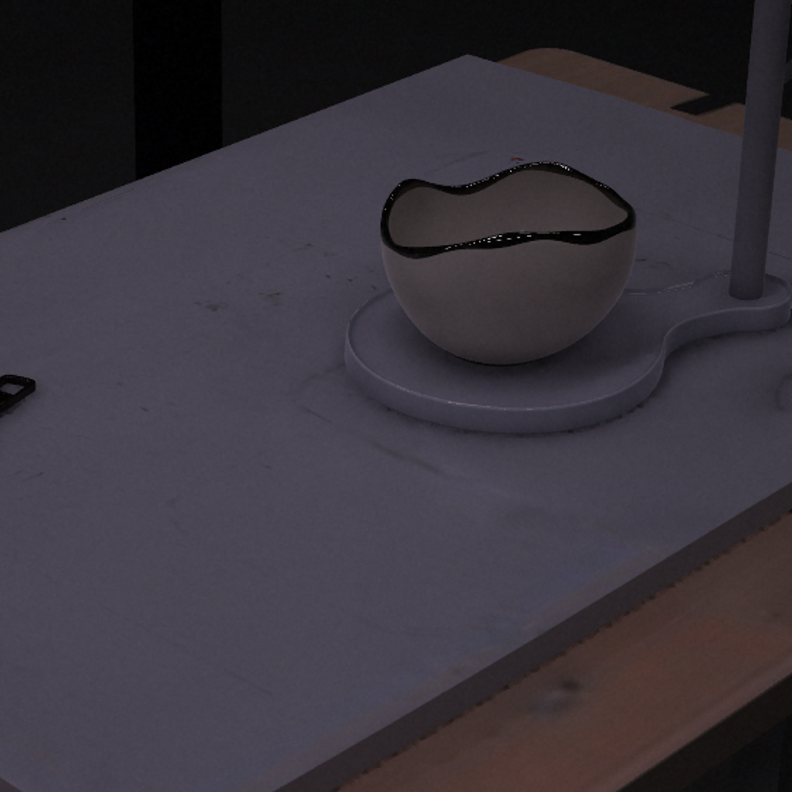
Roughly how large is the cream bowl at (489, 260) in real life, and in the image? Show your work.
Real size ≈ 12.8 cm
Edges: (389, 282), (635, 249)
Apparent size = √((635 - 389)² + (282 - 249)²) = 248 px
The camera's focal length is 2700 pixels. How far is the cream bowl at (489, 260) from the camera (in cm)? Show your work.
Distance from the camera = focal length · real size / apparent size = 2700 · 12.8 / 248 = 139.4 cm
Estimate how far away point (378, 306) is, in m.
1.487
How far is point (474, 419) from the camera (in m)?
1.380
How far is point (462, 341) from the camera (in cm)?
139.4
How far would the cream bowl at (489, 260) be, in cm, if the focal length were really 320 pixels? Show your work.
Distance from the camera = focal length · real size / apparent size = 320 · 12.8 / 248 = 16.5 cm
